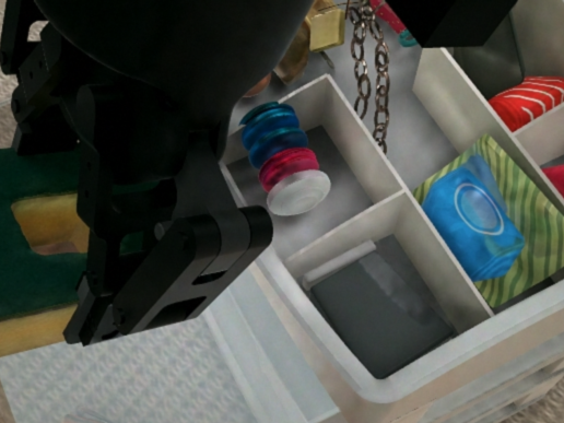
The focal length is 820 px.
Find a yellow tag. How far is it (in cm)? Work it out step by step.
Position in the image: (335, 26)
Edges: (311, 23), (344, 35)
Apparent size = sqrt((344 - 311)^2 + (35 - 23)^2) = 35 px
Real size: about 1.5 cm
Distance = focal length * real size / apparent size = 820 * 1.5 / 35 = 35.1 cm
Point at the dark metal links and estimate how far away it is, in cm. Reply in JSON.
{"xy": [365, 97], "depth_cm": 32.0}
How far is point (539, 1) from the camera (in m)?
0.324
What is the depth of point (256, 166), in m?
0.328
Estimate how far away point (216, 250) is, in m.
0.206
